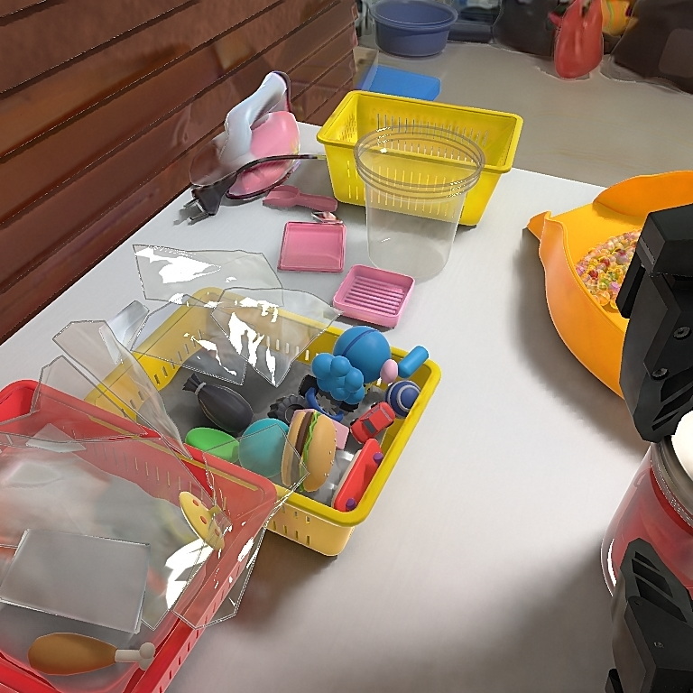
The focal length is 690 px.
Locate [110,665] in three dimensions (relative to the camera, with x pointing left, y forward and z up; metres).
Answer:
(0.090, 0.264, -0.122)

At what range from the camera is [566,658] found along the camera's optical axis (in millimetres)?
314

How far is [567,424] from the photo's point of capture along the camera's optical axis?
16.46 inches

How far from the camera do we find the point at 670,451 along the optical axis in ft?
0.892

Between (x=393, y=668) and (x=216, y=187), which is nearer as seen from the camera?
(x=393, y=668)

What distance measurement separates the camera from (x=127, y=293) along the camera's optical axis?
1.630 ft

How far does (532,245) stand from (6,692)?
462 millimetres

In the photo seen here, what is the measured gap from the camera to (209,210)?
1.877ft

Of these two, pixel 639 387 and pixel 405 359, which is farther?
pixel 405 359

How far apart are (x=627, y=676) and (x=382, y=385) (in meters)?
0.196

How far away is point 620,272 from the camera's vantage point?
1.689ft

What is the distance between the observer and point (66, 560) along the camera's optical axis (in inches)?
10.54

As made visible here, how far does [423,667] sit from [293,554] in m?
0.082

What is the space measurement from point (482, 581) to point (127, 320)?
0.736 feet

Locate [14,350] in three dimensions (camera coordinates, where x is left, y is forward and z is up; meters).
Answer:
(0.215, 0.450, -0.003)

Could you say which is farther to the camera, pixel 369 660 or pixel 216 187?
pixel 216 187

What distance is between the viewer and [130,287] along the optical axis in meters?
0.502
